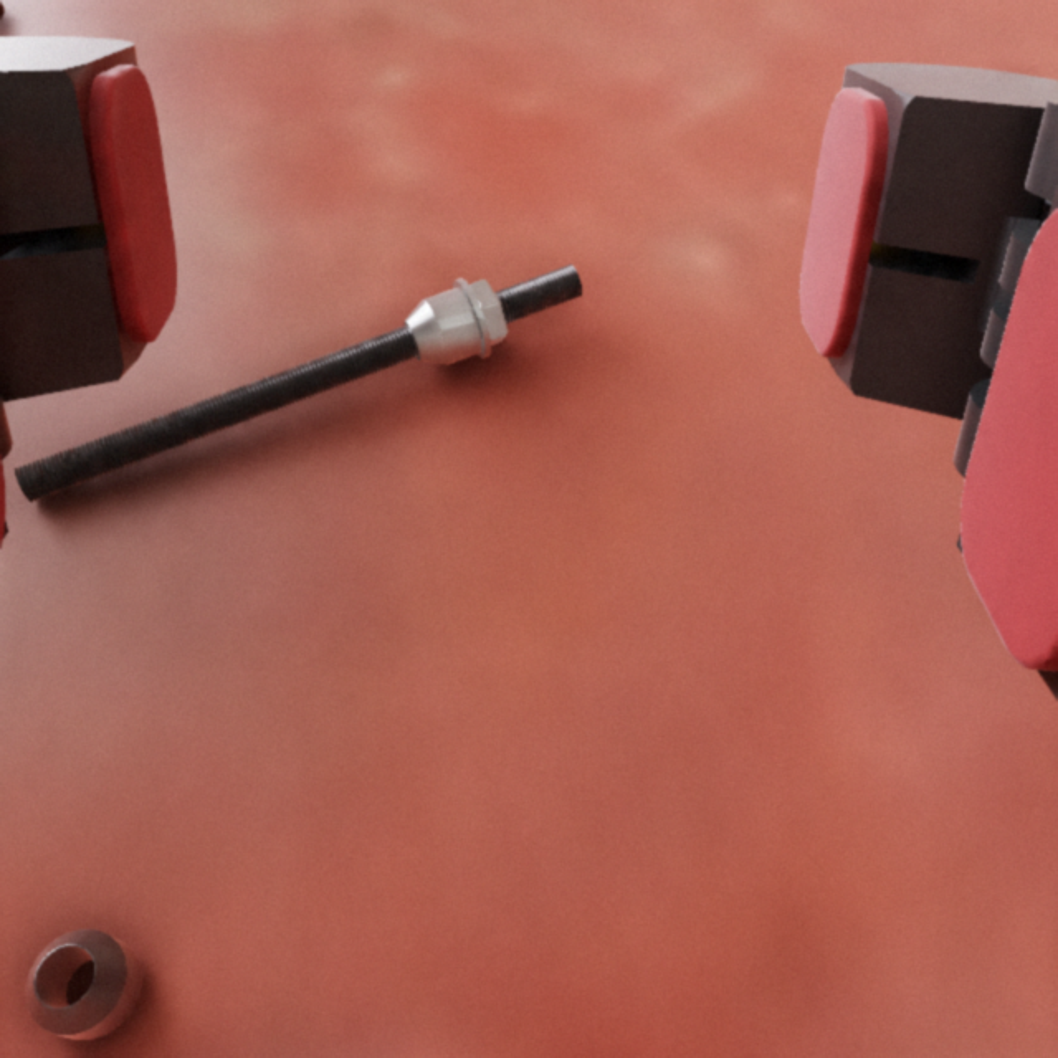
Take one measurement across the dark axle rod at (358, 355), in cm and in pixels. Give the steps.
Actual span ≈ 13.8 cm
Edges: (15, 470), (579, 282)
Span in pixels = sqrt((579 - 15)^2 + (470 - 282)^2) = 595 px
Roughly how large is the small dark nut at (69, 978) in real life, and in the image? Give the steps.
Actual span ≈ 1.8 cm
Edges: (34, 961), (132, 1010)
Span in pixels = sqrt((132 - 34)^2 + (1010 - 961)^2) = 110 px
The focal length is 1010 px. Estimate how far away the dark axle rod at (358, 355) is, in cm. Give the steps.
Depth = focal length * actual span / span in pixels = 1010 * 13.8 / 595 = 23.4 cm
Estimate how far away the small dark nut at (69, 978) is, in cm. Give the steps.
Depth = focal length * actual span / span in pixels = 1010 * 1.8 / 110 = 16.5 cm
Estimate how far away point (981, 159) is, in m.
0.118
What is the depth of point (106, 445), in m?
0.227
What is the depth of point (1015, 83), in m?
0.136
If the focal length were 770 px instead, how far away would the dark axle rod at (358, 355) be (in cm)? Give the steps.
Depth = focal length * actual span / span in pixels = 770 * 13.8 / 595 = 17.9 cm
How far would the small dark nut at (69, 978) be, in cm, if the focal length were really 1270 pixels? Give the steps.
Depth = focal length * actual span / span in pixels = 1270 * 1.8 / 110 = 20.8 cm
